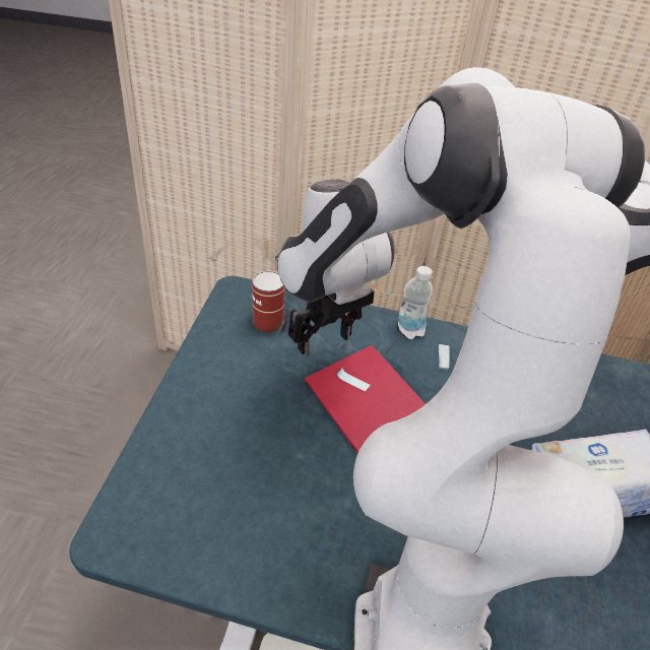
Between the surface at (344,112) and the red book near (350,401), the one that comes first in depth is the red book near (350,401).
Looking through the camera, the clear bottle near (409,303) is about 1.18 meters away.
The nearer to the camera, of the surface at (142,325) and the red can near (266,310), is the red can near (266,310).
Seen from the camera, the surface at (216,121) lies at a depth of 1.47 meters.
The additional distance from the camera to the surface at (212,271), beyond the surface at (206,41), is 0.47 meters.
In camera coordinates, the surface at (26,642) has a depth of 1.42 meters.
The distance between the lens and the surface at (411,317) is 1.20 meters.
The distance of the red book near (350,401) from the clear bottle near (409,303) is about 0.25 meters.
